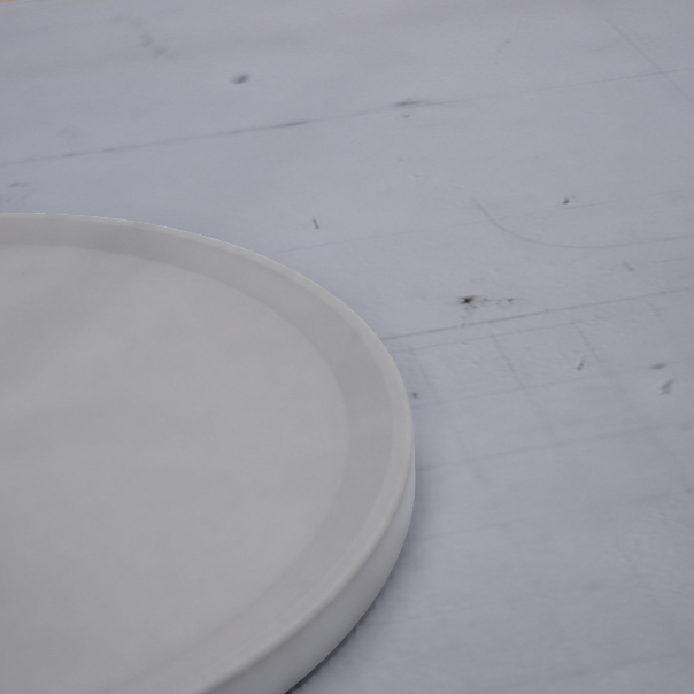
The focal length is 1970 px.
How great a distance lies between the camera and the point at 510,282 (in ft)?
1.550

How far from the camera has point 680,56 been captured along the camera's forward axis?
1.932 feet

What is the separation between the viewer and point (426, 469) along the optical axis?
40.5cm

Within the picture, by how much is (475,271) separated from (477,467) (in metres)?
0.085

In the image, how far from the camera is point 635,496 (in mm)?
393

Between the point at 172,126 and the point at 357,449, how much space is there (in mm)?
196

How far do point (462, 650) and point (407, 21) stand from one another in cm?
31.3

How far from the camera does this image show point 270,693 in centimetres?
34.0

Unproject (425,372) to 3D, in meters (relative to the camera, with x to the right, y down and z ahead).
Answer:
(0.017, 0.006, 0.438)

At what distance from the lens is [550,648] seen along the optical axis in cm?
35.3

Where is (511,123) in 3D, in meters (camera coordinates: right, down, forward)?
(0.046, -0.062, 0.552)

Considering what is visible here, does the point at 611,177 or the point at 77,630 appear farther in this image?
the point at 611,177

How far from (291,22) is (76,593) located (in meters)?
0.311

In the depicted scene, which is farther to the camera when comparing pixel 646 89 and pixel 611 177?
pixel 646 89

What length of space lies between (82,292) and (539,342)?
106 millimetres

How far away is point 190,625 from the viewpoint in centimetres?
34.6

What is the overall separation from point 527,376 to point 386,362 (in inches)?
1.45

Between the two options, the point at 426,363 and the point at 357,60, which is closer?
the point at 426,363

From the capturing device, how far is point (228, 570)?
1.180ft

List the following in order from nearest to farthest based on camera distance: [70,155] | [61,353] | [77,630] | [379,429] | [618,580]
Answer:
[77,630]
[618,580]
[379,429]
[61,353]
[70,155]

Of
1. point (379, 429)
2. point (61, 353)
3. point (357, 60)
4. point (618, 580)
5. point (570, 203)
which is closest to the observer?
point (618, 580)

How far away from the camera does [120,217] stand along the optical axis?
512 mm

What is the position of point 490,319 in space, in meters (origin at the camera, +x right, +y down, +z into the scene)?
(0.033, -0.006, 0.457)
